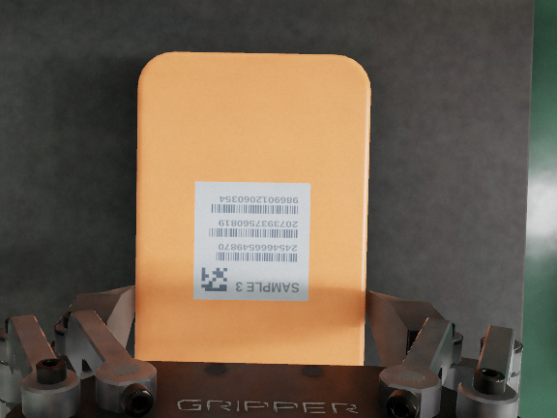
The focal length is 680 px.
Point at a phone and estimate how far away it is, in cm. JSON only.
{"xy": [220, 133], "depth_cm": 22.2}
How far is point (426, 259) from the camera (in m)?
0.263
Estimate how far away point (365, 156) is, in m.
0.223
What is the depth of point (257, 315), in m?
0.225
